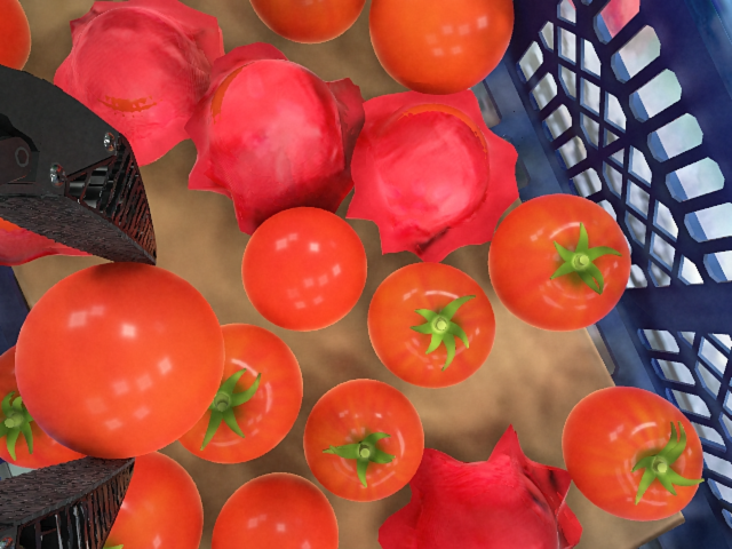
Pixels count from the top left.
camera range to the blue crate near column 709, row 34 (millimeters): 172
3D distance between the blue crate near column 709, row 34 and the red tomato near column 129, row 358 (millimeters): 200
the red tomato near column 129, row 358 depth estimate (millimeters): 152
